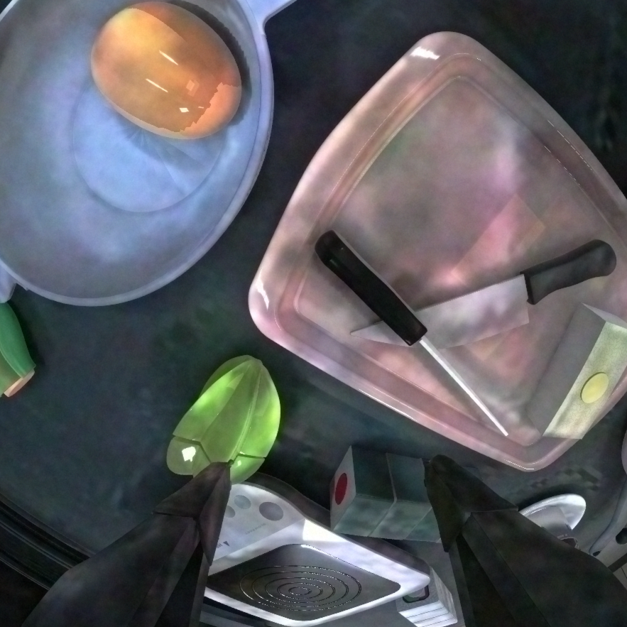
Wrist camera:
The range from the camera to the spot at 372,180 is 0.14 m.
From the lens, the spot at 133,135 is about 0.13 m away.
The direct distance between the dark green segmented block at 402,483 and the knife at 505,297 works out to 0.11 m.
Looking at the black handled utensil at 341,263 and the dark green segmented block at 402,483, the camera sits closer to the black handled utensil.
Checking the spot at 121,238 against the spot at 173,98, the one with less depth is the spot at 173,98.
